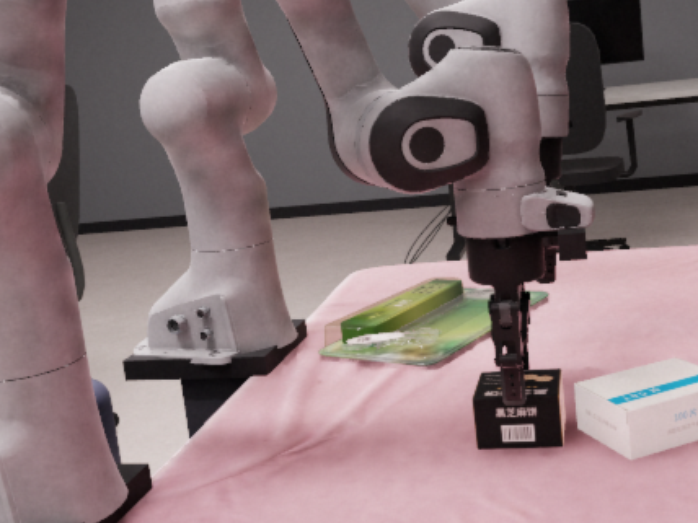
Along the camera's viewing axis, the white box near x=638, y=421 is 0.96 metres out.
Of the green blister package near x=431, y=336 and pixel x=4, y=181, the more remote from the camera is the green blister package near x=431, y=336.
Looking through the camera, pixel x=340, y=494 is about 0.96 metres away.
